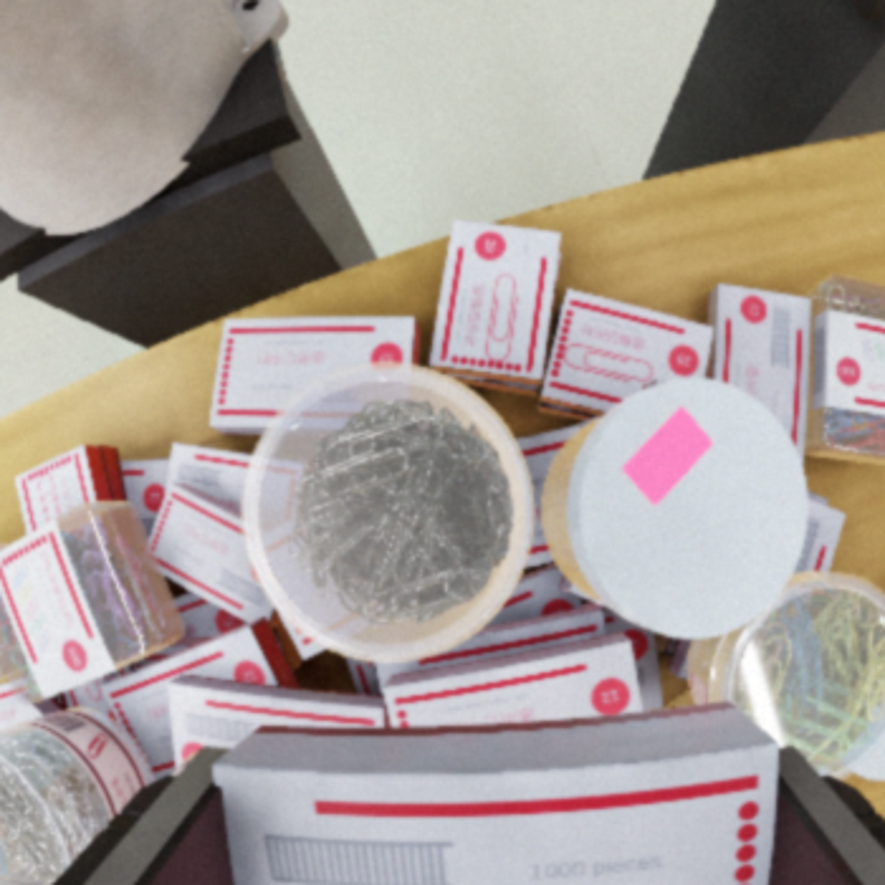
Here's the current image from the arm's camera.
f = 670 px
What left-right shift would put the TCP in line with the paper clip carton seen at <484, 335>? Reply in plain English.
Lining my fingers up with the paper clip carton seen at <484, 335> takes a sideways move of 0.5 centimeters to the left.
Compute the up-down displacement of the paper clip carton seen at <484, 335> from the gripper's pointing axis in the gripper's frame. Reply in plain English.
In end-effector coordinates, the vertical delta from the gripper's pointing axis to the paper clip carton seen at <484, 335> is 8.1 centimeters up.
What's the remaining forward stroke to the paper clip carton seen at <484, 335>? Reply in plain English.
Along where the gripper points, the separation between its tips and the paper clip carton seen at <484, 335> is 14.2 centimeters.
